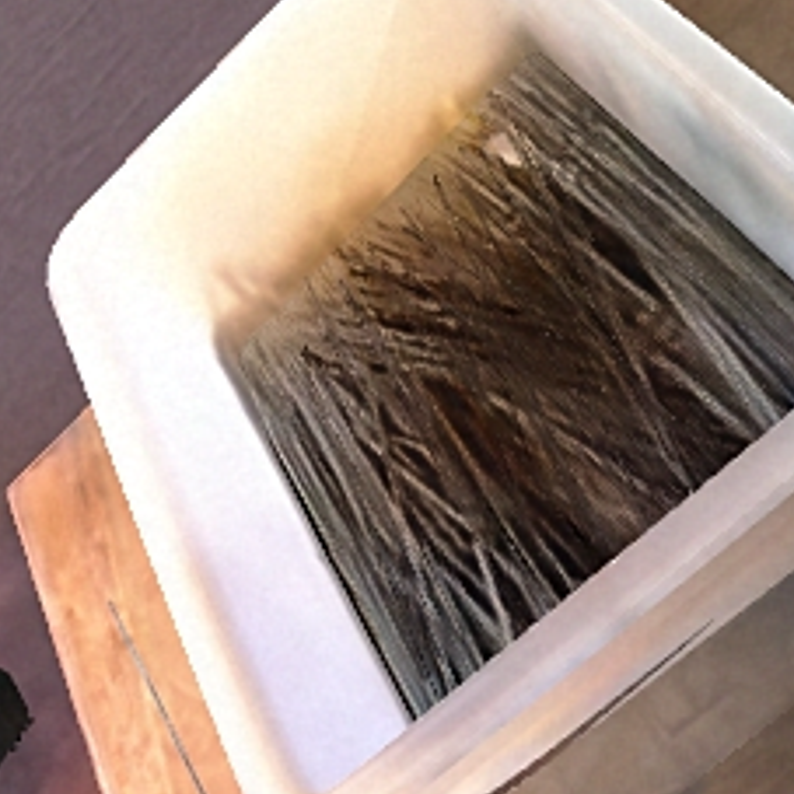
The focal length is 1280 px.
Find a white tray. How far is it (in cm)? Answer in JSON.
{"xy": [417, 68], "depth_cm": 71.8}
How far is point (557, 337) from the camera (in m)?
0.627
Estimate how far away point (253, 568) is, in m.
0.601
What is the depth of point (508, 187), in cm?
68.9
